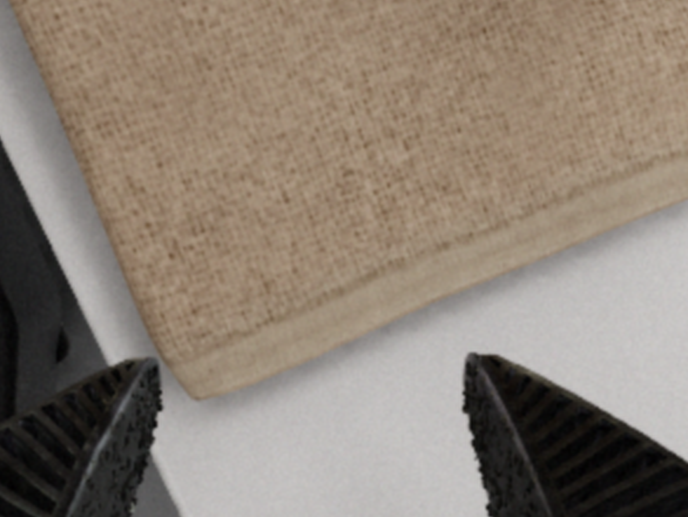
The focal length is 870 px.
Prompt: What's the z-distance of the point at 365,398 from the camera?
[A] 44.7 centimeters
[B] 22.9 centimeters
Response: B

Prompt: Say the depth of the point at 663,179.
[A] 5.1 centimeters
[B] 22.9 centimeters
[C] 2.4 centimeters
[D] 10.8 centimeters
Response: B

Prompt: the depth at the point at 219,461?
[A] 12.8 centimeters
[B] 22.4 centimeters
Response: B

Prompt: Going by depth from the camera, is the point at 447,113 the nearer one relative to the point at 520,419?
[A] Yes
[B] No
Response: B

